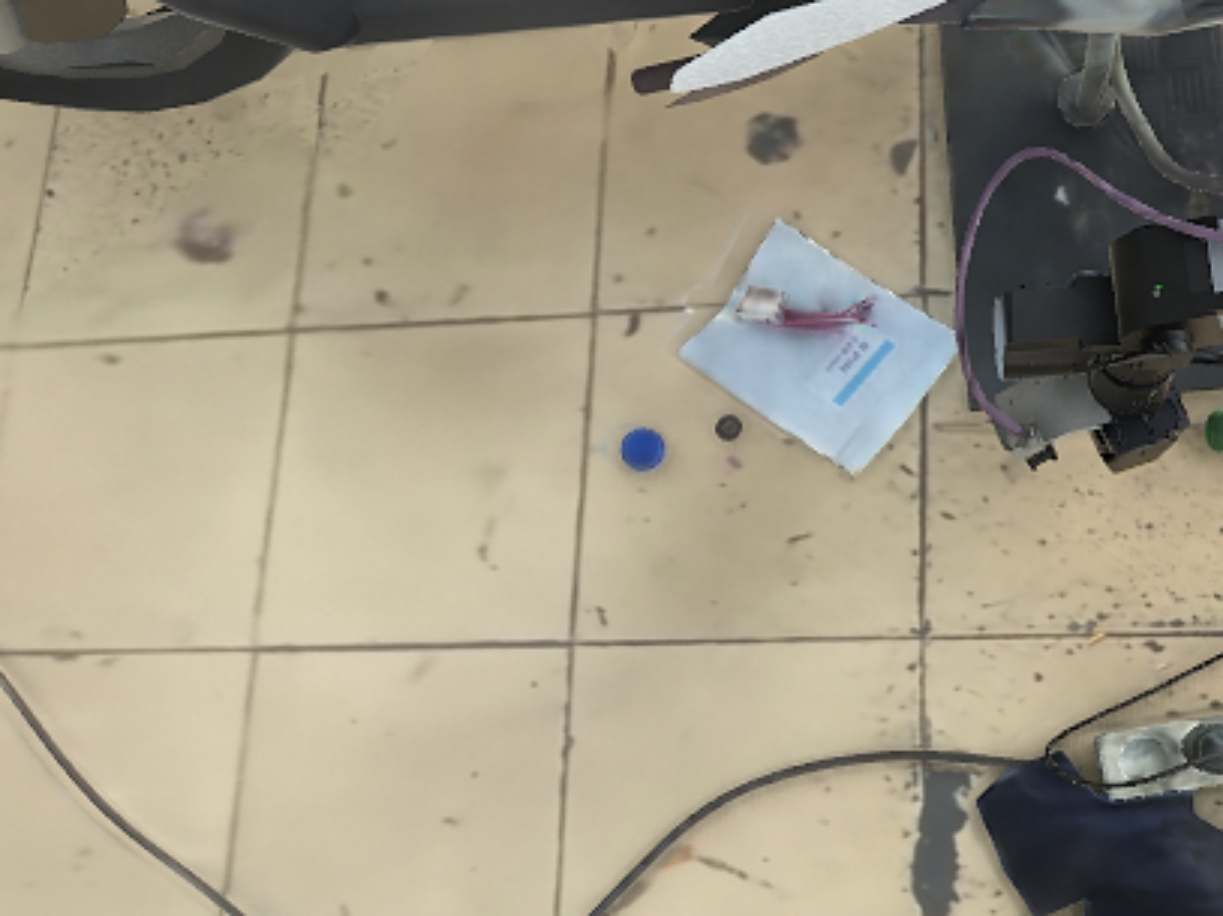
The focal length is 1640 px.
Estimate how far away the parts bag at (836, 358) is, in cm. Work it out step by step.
Real span ≈ 19.3 cm
Edges: (733, 290), (913, 409)
Apparent span = √((913 − 733)² + (409 − 290)²) = 216 px
Depth = focal length × real span / apparent span = 1640 × 19.3 / 216 = 146.5 cm
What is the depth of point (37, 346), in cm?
158.9
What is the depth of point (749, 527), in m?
1.378
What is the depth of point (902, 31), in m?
1.493
